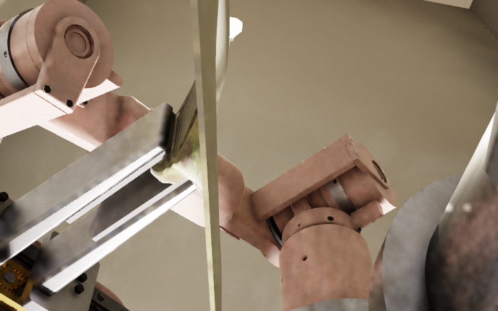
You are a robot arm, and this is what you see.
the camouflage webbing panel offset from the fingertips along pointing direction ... 0.062 meters
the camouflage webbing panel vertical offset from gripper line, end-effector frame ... down 0.044 meters
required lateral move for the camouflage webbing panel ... left
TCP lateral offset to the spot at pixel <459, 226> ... right 0.061 meters
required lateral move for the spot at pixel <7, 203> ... left
